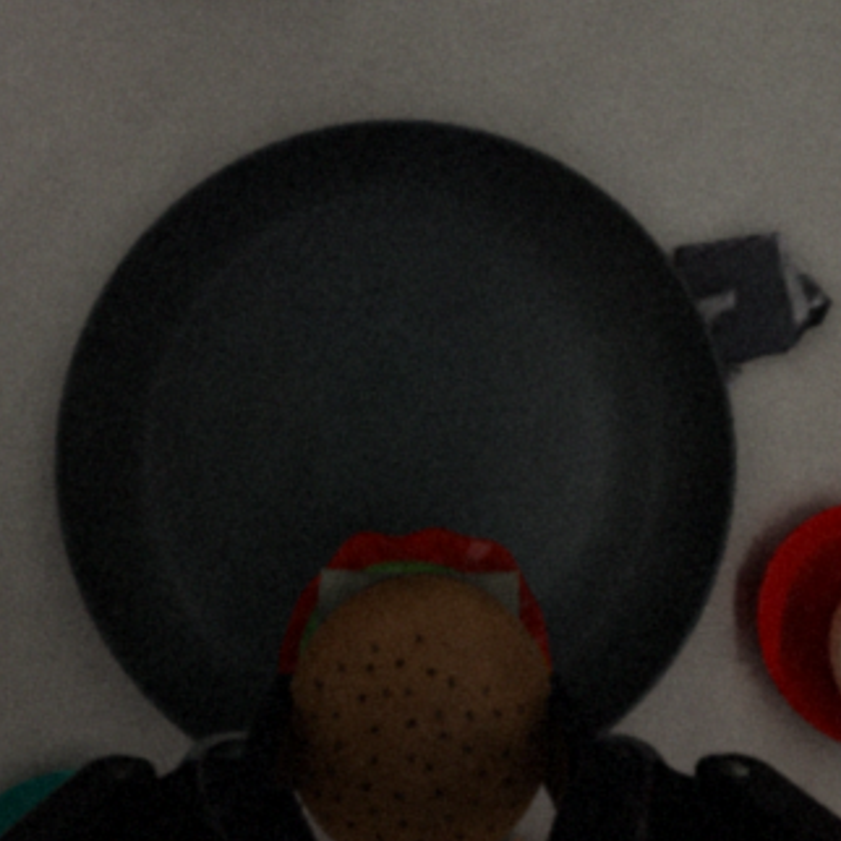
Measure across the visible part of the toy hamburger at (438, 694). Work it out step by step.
True size ≈ 5.9 cm
Edges: (290, 694), (547, 694)
Size in pixels = 547 - 290 = 257 px
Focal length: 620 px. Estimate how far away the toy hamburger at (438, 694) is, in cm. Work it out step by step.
Distance = focal length * true size / size in pixels = 620 * 5.9 / 257 = 14.2 cm
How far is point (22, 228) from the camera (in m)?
0.272
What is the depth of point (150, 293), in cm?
24.8
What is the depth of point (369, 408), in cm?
26.0
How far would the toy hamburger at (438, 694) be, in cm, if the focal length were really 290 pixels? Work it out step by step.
Distance = focal length * true size / size in pixels = 290 * 5.9 / 257 = 6.7 cm
